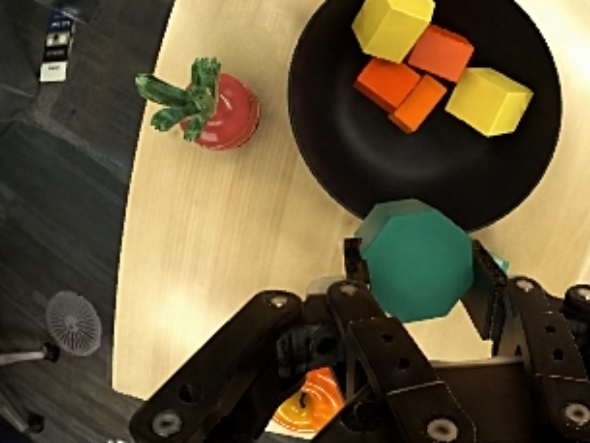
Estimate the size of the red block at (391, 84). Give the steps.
Physical size ≈ 3.2 cm
Edge pixels: (366, 65), (406, 95)
Apparent size = √((406 − 366)² + (95 − 65)²) = 50 px
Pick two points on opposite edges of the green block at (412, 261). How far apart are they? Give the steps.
Physical size ≈ 4.6 cm
Edge pixels: (363, 222), (459, 299)
Apparent size = √((459 − 363)² + (299 − 222)²) = 123 px
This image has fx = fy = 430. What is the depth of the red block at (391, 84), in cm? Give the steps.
Depth = focal length × physical size ÷ apparent size = 430 × 3.2 ÷ 50 = 27.5 cm
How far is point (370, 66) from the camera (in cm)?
25.6
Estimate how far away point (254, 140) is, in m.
0.30
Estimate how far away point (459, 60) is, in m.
0.25
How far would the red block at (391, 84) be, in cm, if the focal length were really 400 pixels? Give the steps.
Depth = focal length × physical size ÷ apparent size = 400 × 3.2 ÷ 50 = 25.6 cm
